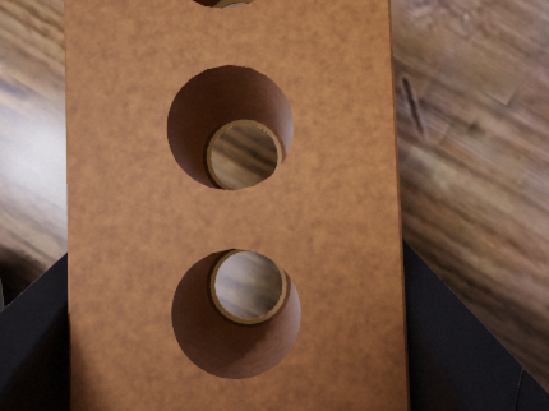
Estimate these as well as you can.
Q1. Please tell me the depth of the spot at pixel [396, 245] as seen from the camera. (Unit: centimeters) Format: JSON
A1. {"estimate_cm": 7.1}

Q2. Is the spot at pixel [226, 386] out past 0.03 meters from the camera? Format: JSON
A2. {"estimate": true}

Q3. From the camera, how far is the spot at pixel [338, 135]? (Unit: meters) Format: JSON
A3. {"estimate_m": 0.071}

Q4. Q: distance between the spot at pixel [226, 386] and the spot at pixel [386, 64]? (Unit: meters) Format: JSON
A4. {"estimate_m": 0.055}

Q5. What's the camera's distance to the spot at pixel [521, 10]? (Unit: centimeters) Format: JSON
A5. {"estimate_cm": 15.8}

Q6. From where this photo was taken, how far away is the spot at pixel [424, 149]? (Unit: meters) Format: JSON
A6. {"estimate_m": 0.156}

